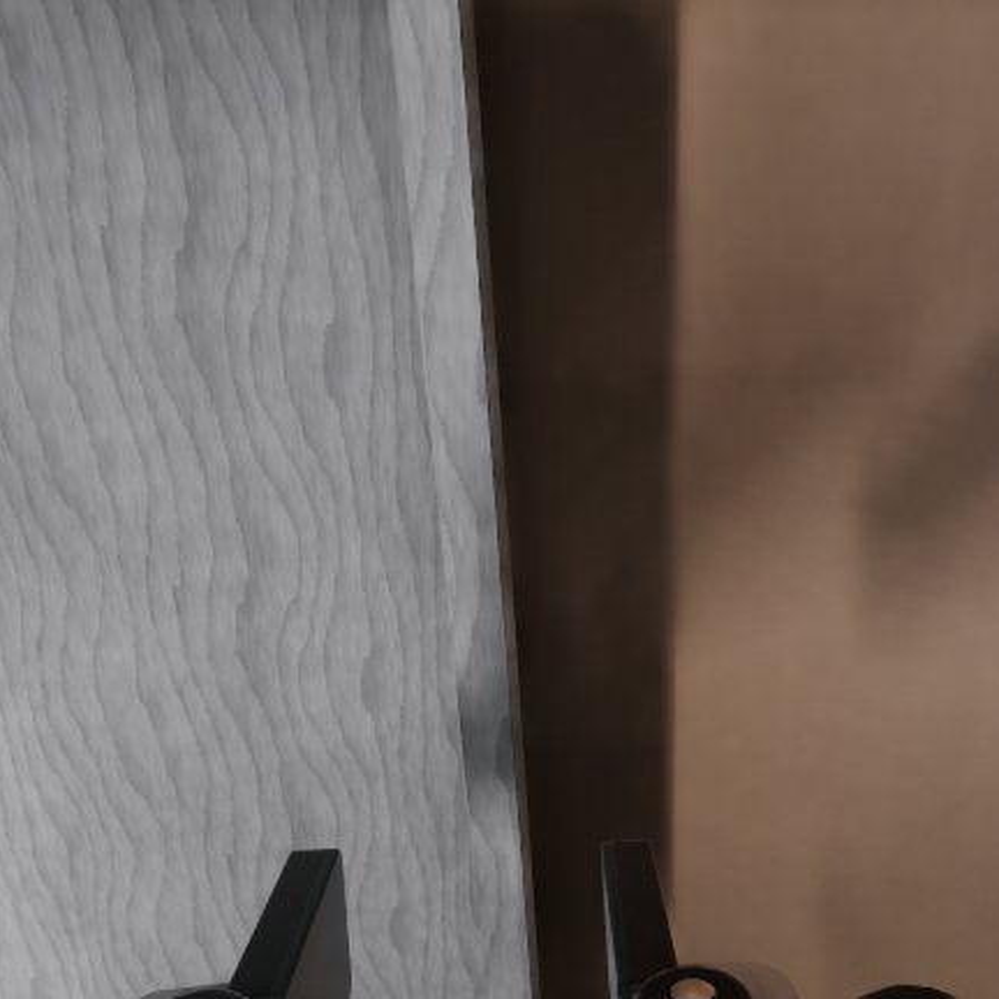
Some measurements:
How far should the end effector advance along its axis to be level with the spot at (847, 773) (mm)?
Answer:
about 72 mm
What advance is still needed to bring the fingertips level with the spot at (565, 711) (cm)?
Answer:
about 7 cm
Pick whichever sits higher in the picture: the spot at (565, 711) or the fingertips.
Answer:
the spot at (565, 711)
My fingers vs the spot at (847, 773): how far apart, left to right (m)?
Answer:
right by 0.07 m
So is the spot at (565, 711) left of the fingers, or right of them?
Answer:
right
